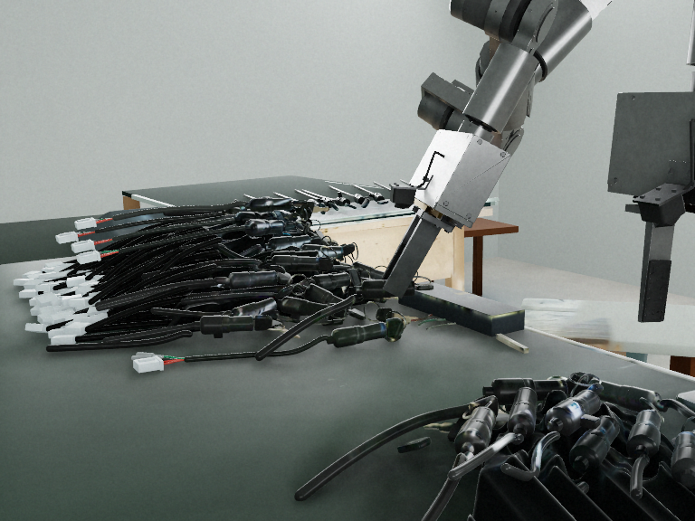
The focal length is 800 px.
- Need to know the nearer one: the spot at pixel (295, 251) or the spot at pixel (519, 16).
= spot at pixel (519, 16)
- Is the spot at pixel (493, 23) farther from the camera than the spot at pixel (573, 482)? True or false?
= true
- Quick one: depth of the ignition switch located at (370, 290)? [mm] Digits only.
= 873
- Tell me if the spot at pixel (656, 440) is farther away than the spot at pixel (61, 306). True or false?
= false
- Under 3100 mm from the camera, the spot at pixel (12, 233)? True or false?
= true
- Give an estimate of the distance between the spot at pixel (493, 23) and the ignition switch located at (370, 290). [mm] Digits only.
= 311
- Please compute the straight-line distance between the spot at pixel (12, 233) and the spot at pixel (295, 251). [mm] Digits only.
= 903
